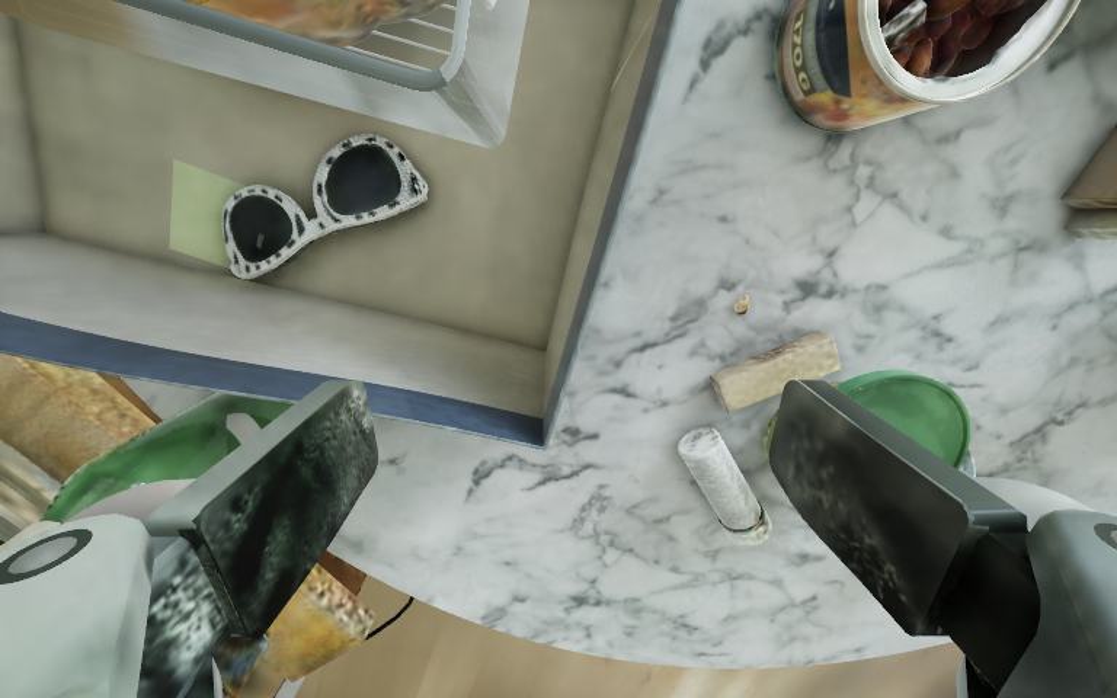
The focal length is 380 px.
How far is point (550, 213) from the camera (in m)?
0.224
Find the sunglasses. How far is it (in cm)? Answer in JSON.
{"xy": [403, 183], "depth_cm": 20.7}
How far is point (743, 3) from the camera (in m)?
0.195
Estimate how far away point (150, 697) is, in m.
0.039
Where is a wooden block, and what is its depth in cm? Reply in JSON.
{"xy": [818, 351], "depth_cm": 24.0}
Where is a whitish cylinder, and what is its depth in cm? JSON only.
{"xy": [748, 519], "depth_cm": 26.3}
